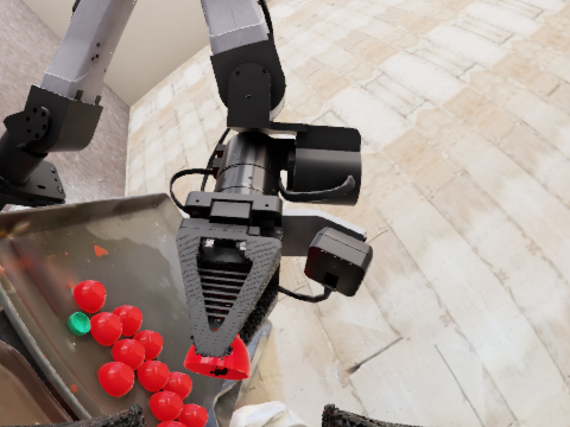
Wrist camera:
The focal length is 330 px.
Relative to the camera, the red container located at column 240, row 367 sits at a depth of 17.6 centimetres.
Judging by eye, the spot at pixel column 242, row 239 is 20.1 centimetres from the camera.
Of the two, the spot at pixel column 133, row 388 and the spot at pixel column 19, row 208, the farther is the spot at pixel column 19, row 208.
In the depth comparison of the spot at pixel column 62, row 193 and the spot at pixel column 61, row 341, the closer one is the spot at pixel column 61, row 341.
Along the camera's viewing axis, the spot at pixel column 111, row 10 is 25.8 centimetres out.
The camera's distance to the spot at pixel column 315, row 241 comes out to 21.9 centimetres.
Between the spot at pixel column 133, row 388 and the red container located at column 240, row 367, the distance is 24.2 centimetres.
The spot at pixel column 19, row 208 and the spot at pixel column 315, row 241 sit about 82.8 centimetres from each other.
